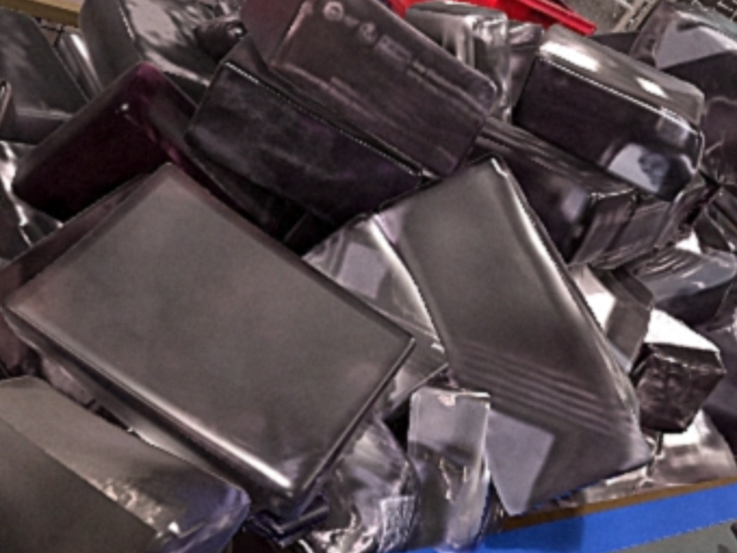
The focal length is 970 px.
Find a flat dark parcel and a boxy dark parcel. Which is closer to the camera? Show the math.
Flat dark parcel: pixel (224, 391), depth ≈ 79.1 cm
Boxy dark parcel: pixel (304, 27), depth ≈ 87.3 cm
Compare the depths: 79.1 < 87.3
Answer: flat dark parcel
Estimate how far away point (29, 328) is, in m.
0.793
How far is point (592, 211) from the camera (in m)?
1.106
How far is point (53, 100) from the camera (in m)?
1.286
